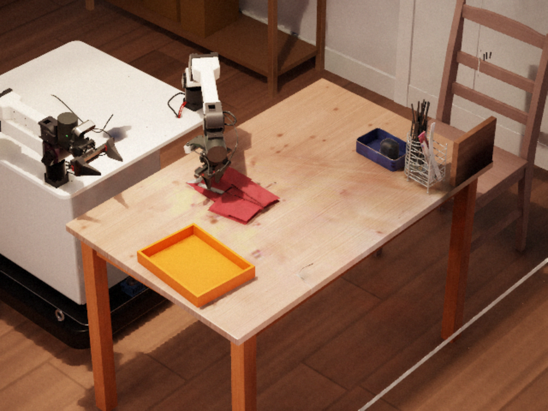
Which is farther away in this picture, the box near (208, 273) or the chair near (519, 166)?
Answer:
The chair
What depth does the camera see the wooden board near (479, 151) at? I need it in metres.
Answer:
Approximately 4.45 meters
From the camera, how far is the spot at pixel (379, 318)? I need it in metres.
Answer:
Approximately 5.06 meters
The spot at pixel (384, 392) — depth? I need it in metres.
Answer:
Approximately 4.59 meters
Tell me the distance between the chair near (519, 166) and the box near (208, 273). I need it in metres.
Answer:
Approximately 1.49 meters
distance the spot at pixel (103, 169) and the wooden board near (479, 151)
I need it in metres.
Answer:
Approximately 1.18 meters
what is distance of the silver wire utensil holder near (409, 169) to the camera
I need it in metres.
Answer:
Approximately 4.43 meters
Range to the spot at pixel (215, 402)? I need it in metres.
Answer:
Approximately 4.70 meters
